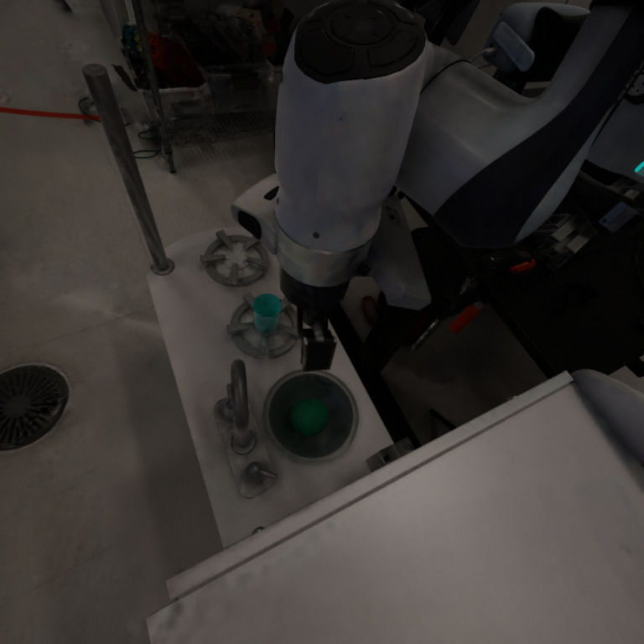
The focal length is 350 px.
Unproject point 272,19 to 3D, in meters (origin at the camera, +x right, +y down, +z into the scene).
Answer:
(-0.200, -1.234, 1.439)

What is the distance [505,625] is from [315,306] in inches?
10.41

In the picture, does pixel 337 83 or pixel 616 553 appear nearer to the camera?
pixel 337 83

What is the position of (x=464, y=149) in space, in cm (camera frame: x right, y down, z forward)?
(9.2, -11.2, 22.9)

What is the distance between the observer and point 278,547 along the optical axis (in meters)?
0.182

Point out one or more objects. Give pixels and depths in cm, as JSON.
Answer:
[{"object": "sink faucet", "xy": [240, 376], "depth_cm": 44.6}, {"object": "green ball", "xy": [311, 414], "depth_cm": 60.4}, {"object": "teal cup", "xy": [265, 305], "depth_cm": 64.4}]

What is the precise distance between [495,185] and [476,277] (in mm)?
248

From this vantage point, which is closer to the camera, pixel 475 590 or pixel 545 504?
pixel 475 590

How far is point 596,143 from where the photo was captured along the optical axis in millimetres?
547

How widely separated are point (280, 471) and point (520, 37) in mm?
796

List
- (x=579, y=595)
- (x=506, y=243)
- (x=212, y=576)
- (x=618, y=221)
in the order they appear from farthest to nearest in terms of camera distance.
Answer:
(x=618, y=221), (x=506, y=243), (x=579, y=595), (x=212, y=576)

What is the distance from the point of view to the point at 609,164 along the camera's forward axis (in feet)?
1.808

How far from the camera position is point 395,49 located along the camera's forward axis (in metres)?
0.176

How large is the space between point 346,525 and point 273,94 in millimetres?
1782

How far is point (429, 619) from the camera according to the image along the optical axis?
17.7 cm

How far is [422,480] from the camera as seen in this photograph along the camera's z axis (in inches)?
8.30

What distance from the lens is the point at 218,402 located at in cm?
57.5

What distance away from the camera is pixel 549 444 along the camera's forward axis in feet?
0.774
